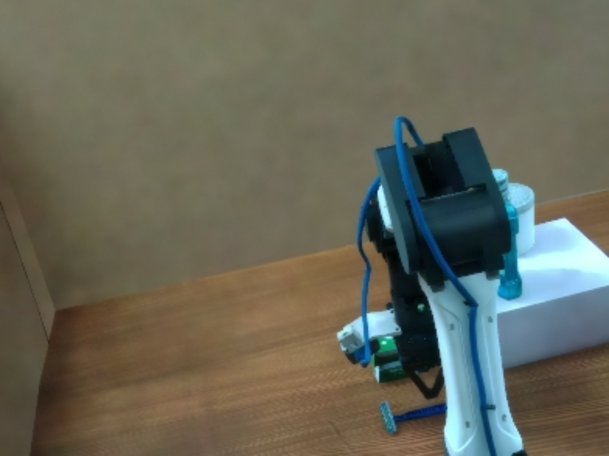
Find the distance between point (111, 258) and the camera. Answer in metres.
1.61
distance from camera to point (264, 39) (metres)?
1.48
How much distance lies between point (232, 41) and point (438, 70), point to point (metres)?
0.33
